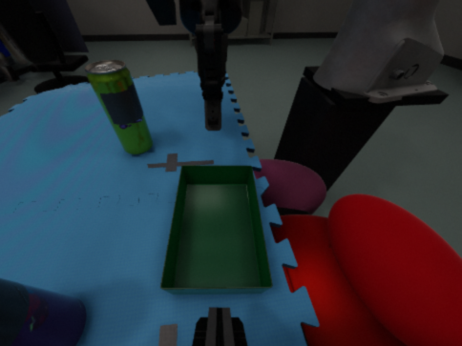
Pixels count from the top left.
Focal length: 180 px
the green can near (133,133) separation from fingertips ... 0.304 m
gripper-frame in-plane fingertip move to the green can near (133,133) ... 0.149 m left; 0.182 m up
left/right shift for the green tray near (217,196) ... 0.002 m left
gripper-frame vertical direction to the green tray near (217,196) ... up
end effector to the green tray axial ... 0.170 m
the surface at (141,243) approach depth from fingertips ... 0.124 m
